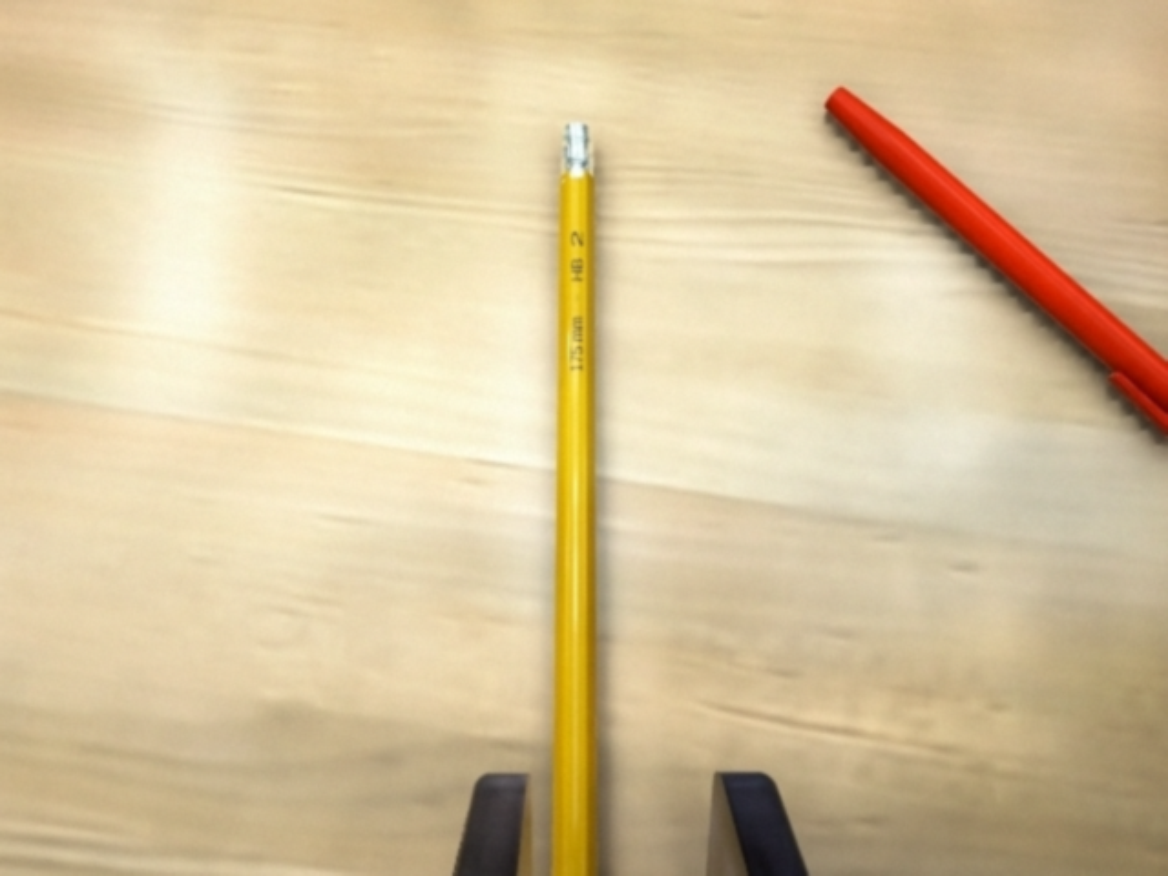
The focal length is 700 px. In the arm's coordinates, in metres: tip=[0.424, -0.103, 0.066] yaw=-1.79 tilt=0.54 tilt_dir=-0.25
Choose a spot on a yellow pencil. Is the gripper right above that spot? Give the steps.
Yellow pencil: at (579, 227)
Spot straight below the gripper: (607, 759)
Gap right in the picture ≈ -0.007 m
Gap up in the picture ≈ 0.108 m
Picture right, in the arm's axes = (cos(yaw), sin(yaw)) = (cos(-1.79), sin(-1.79)) = (-0.217, -0.976)
Picture up, in the arm's axes = (-sin(yaw), cos(yaw)) = (0.976, -0.217)
Move = gap right * picture right + gap up * picture up = -0.007 * (-0.217, -0.976) + 0.108 * (0.976, -0.217) = (0.107, -0.017) m
New position = tip + move = (0.424, -0.103) + (0.107, -0.017) = (0.531, -0.120) m
Length of the move = sqrt(0.107^2 + (-0.017)^2) = 0.108 m
Lined up (within 0.02 m)? 0.108 >= 0.02, so no
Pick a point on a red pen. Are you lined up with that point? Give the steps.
Red pen: at (862, 121)
Spot straight below the gripper: (607, 759)
Gap right in the picture ≈ 0.059 m
Gap up in the picture ≈ 0.137 m
Picture right, in the arm's axes = (cos(yaw), sin(yaw)) = (cos(-1.79), sin(-1.79)) = (-0.217, -0.976)
Picture up, in the arm's axes = (-sin(yaw), cos(yaw)) = (0.976, -0.217)
Move = gap right * picture right + gap up * picture up = 0.059 * (-0.217, -0.976) + 0.137 * (0.976, -0.217) = (0.121, -0.087) m
New position = tip + move = (0.424, -0.103) + (0.121, -0.087) = (0.545, -0.190) m
Length of the move = sqrt(0.121^2 + (-0.087)^2) = 0.149 m
Lined up (within 0.02 m)? 0.149 >= 0.02, so no
